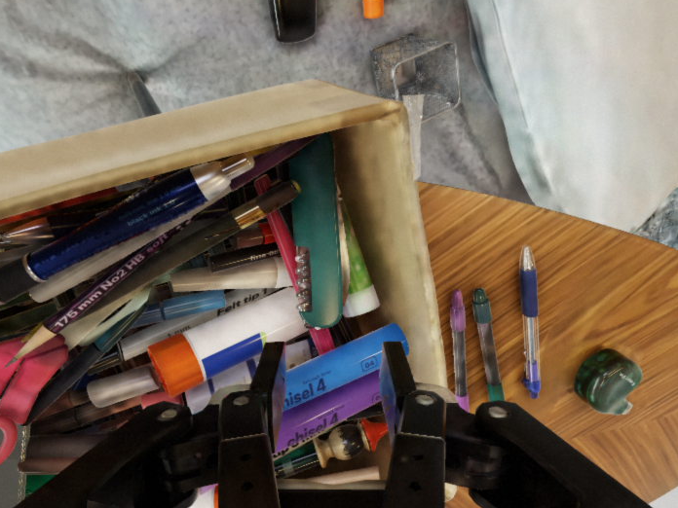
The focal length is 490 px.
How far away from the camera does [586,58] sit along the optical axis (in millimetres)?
634

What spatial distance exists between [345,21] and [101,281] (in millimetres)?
612

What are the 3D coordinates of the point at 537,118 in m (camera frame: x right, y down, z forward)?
(0.275, -0.188, 0.698)

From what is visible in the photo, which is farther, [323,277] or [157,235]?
[323,277]

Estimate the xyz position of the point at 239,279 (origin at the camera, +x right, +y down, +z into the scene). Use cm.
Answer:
(-4.9, 1.3, 23.9)

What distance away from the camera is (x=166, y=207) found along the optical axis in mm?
180

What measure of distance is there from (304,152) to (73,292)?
12.6 cm

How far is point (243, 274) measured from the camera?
0.784 feet

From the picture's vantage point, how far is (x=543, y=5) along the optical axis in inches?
23.74

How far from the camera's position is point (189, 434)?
129 mm

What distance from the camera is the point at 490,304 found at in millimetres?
346

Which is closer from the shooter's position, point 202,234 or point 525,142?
point 202,234

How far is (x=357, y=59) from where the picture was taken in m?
0.74

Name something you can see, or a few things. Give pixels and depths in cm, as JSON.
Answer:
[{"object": "mesh pen holder", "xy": [400, 62], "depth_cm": 65.3}, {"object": "ballpoint", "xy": [115, 223], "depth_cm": 17.9}, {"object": "teal pocket knife", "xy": [319, 219], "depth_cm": 22.1}]

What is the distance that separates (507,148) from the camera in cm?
85.6

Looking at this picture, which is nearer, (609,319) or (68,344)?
(68,344)

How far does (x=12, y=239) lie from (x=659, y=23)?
2.420ft

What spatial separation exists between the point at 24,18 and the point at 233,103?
0.54 metres
